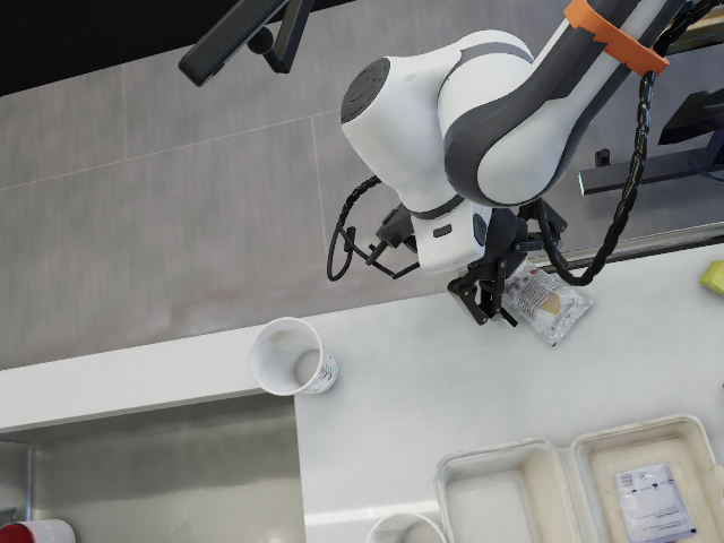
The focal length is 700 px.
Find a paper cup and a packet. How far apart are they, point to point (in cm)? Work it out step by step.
Paper cup: pixel (276, 346), depth: about 85.6 cm
Packet: pixel (541, 307), depth: about 84.5 cm
Offset in the image plane: about 32.6 cm
Depth offset = 85.6 - 84.5 = 1.1 cm
Distance = sqrt(offset in the image plane^2 + depth offset^2) = sqrt(32.6^2 + 1.1^2) = 32.6 cm
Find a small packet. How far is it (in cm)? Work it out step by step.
Position in the image: (658, 513)
Opposite edges: (622, 513), (682, 497)
Span in pixels = sqrt((682 - 622)^2 + (513 - 497)^2) = 62 px
True span: about 6.5 cm
Depth = focal length * true span / span in pixels = 700 * 6.5 / 62 = 73.4 cm
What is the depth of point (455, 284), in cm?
76.7
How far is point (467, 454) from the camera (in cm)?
74.0
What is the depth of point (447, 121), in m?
0.58
